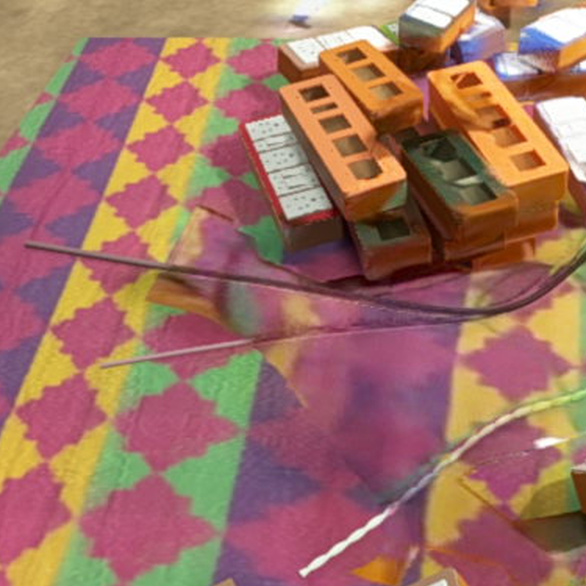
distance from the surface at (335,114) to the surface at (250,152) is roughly 0.149 meters
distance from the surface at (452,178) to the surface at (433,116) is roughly 0.141 meters
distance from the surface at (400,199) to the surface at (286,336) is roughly 0.200 meters
